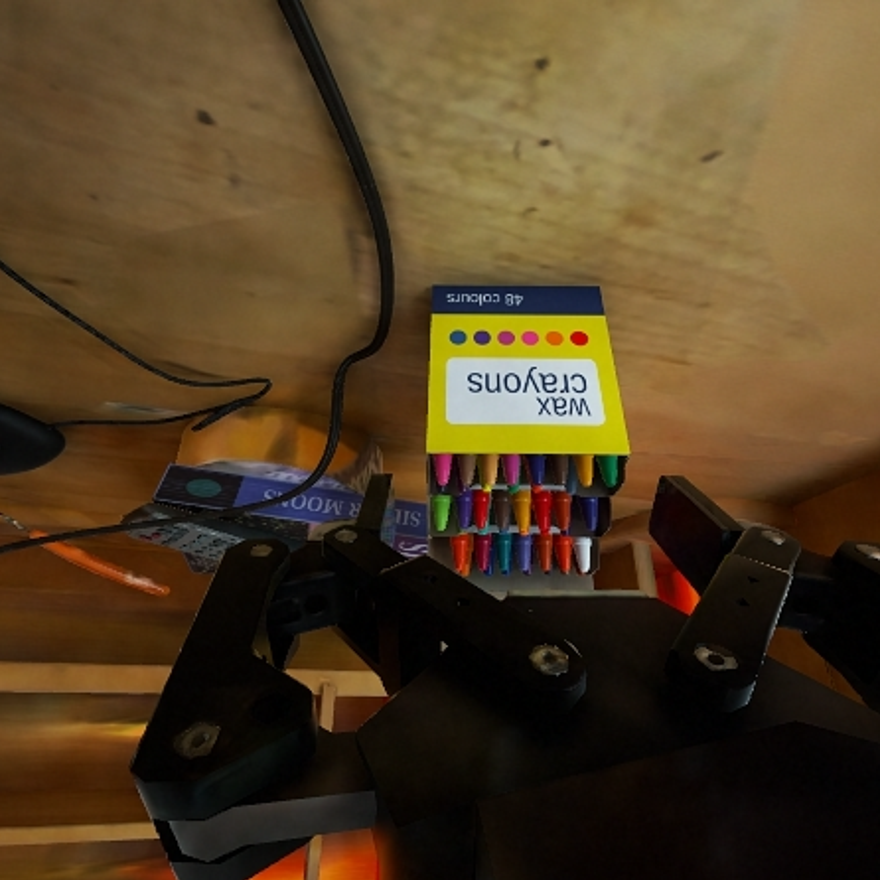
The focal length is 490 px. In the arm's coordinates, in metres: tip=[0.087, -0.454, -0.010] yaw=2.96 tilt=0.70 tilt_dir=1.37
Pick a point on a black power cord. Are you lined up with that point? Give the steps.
Black power cord: pixel (322, 81)
Spot straight below the gripper: (516, 472)
Gap right in the image: about -0.063 m
Gap up in the image: about 0.075 m
Image right, in the arm's axes = (cos(yaw), sin(yaw)) = (cos(2.96), sin(2.96)) = (-0.984, 0.181)
Image up, in the arm's axes = (-sin(yaw), cos(yaw)) = (-0.181, -0.984)
Move = gap right * image right + gap up * image up = -0.063 * (-0.984, 0.181) + 0.075 * (-0.181, -0.984) = (0.048, -0.085) m
Goal = tip + move = (0.087, -0.454) + (0.048, -0.085) = (0.135, -0.539) m
Length of the move = sqrt(0.048^2 + (-0.085)^2) = 0.098 m
Lined up (within 0.02 m)? 0.098 >= 0.02, so no
